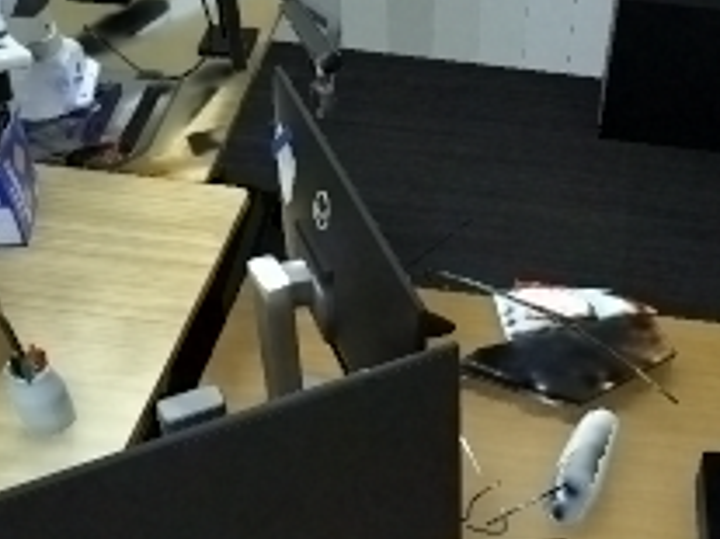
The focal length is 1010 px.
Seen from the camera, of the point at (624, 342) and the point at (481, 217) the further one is the point at (481, 217).
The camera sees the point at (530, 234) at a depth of 3.09 m.
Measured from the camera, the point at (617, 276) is 2.93 m away.
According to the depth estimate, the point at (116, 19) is 2.43 m from the camera.
